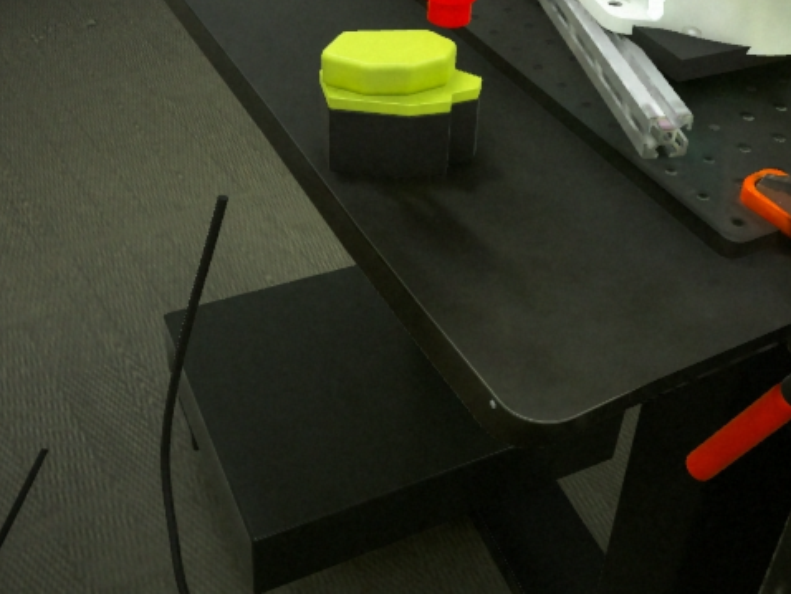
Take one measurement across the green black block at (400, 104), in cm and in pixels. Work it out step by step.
Actual size ≈ 7.9 cm
Edge pixels: (321, 104), (479, 104)
Size in pixels = 479 - 321 = 158 px
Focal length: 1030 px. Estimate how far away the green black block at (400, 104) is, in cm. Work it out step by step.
Depth = focal length × actual size / size in pixels = 1030 × 7.9 / 158 = 51.5 cm
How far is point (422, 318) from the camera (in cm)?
44.0
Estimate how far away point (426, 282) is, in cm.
45.5
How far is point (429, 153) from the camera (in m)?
0.51
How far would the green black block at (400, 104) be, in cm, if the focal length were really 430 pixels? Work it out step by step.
Depth = focal length × actual size / size in pixels = 430 × 7.9 / 158 = 21.5 cm
